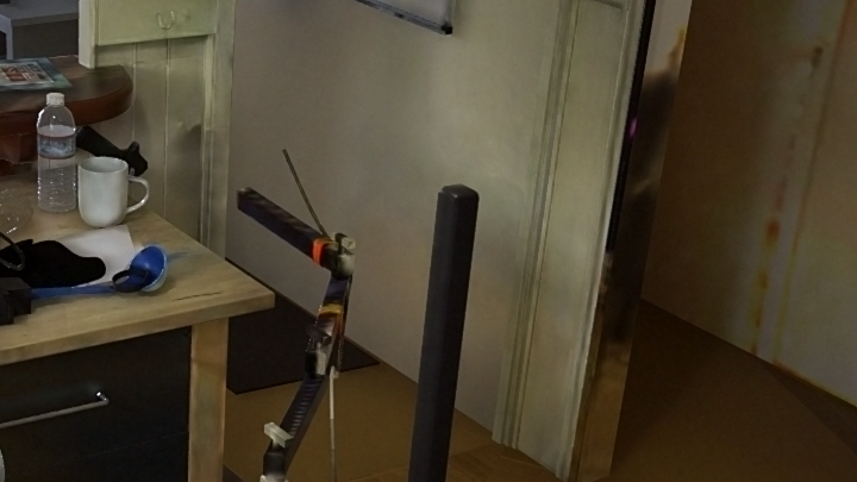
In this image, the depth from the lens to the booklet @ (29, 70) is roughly 295 cm.
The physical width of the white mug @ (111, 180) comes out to 12 cm.
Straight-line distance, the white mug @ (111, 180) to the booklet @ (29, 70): 39 cm.
